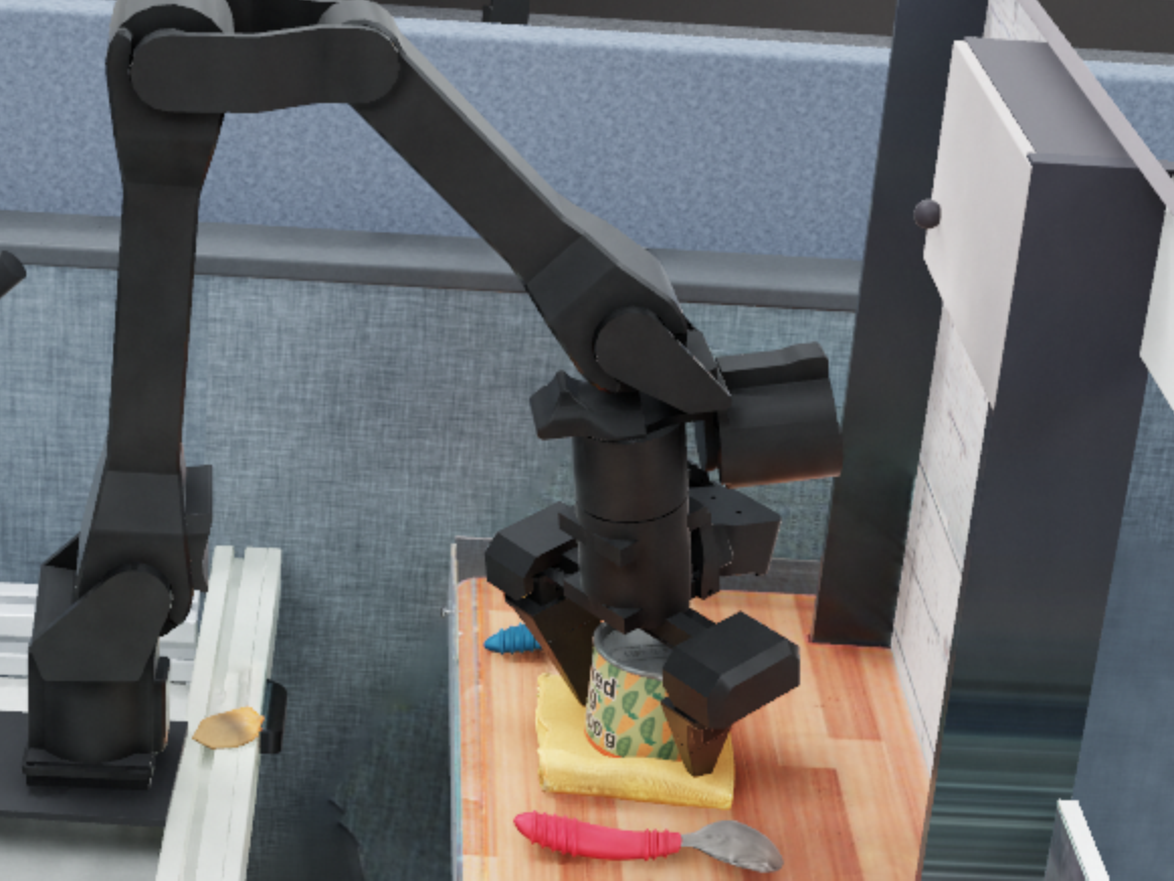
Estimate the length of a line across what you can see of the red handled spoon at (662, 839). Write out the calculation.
True span ~ 13.2 cm
Opposite edges: (515, 828), (777, 849)
Apparent span = sqrt((777 - 515)**2 + (849 - 828)**2) = 263 px
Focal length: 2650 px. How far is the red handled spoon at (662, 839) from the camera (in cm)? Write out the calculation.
Distance from the camera = focal length * true span / apparent span = 2650 * 13.2 / 263 = 133.0 cm
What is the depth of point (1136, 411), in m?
1.108
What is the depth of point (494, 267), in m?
1.535
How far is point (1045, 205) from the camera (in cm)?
107.0
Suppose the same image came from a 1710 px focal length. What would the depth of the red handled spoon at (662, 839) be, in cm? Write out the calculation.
Distance from the camera = focal length * true span / apparent span = 1710 * 13.2 / 263 = 85.8 cm
